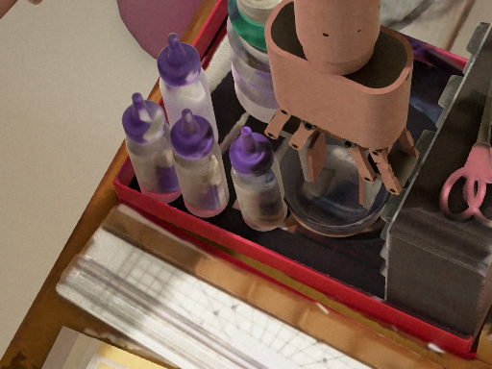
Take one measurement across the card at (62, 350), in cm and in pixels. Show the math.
Real size ≈ 2.7 cm
Opposite edges: (52, 346), (81, 360)
Apparent size = √((81 - 52)² + (360 - 346)²) = 32 px
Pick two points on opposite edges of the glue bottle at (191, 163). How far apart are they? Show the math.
Real size ≈ 3.7 cm
Opposite edges: (175, 168), (221, 156)
Apparent size = √((221 - 175)² + (168 - 156)²) = 48 px
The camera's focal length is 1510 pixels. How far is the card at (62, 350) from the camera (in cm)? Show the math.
Depth = focal length · real size / apparent size = 1510 · 2.7 / 32 = 127.4 cm
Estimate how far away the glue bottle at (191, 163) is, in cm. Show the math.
Depth = focal length · real size / apparent size = 1510 · 3.7 / 48 = 116.4 cm
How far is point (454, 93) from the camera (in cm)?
111.0
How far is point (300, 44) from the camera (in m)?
0.88
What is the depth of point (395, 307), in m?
1.17
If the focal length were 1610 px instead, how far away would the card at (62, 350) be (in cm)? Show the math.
Depth = focal length · real size / apparent size = 1610 · 2.7 / 32 = 135.8 cm
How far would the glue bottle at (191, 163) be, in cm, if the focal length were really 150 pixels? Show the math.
Depth = focal length · real size / apparent size = 150 · 3.7 / 48 = 11.6 cm
